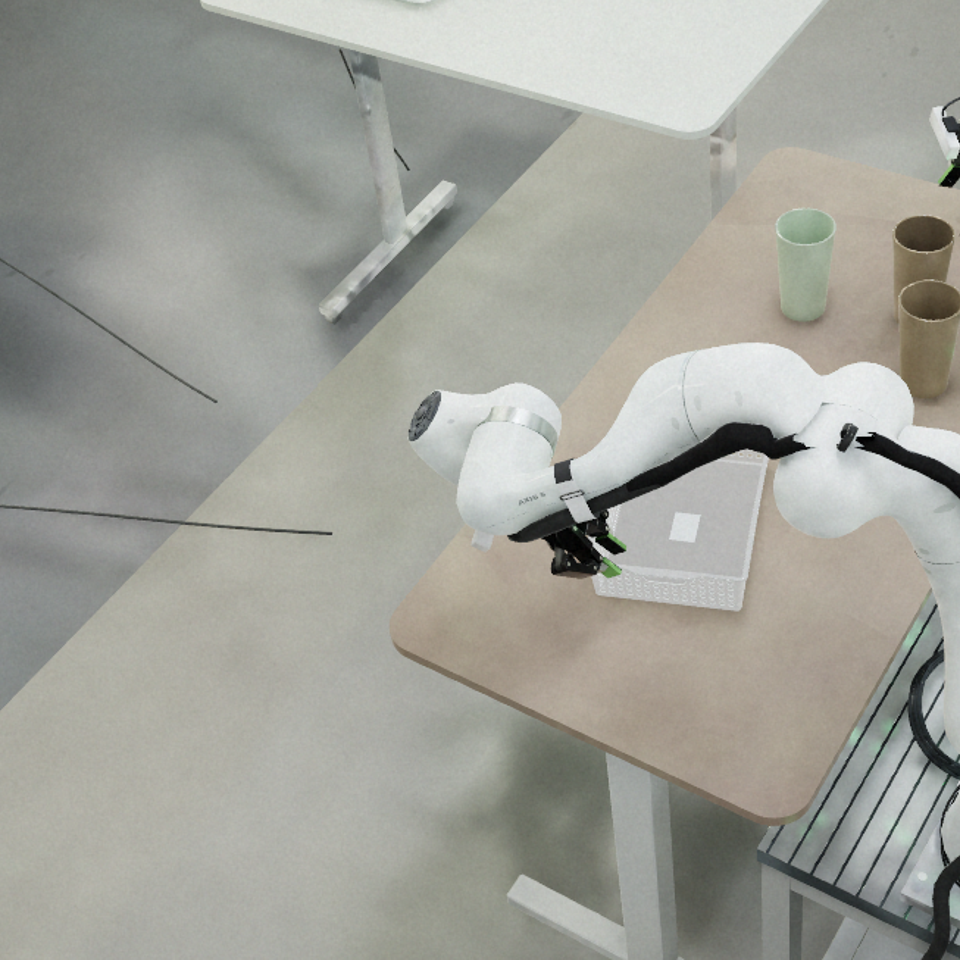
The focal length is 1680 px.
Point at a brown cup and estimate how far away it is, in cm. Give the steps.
Pixel: (929, 362)
Endpoints: (931, 279), (931, 398)
Span in the image = 398 - 279 = 119 px
Real span ~ 17.3 cm
Distance = focal length * real span / span in the image = 1680 * 17.3 / 119 = 244.2 cm
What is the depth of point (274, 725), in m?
3.239
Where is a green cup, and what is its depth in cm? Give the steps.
Pixel: (800, 241)
Endpoints: (805, 209), (805, 321)
Span in the image = 321 - 209 = 112 px
Real span ~ 17.2 cm
Distance = focal length * real span / span in the image = 1680 * 17.2 / 112 = 258.0 cm
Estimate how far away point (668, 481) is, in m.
1.769
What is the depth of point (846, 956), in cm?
263.4
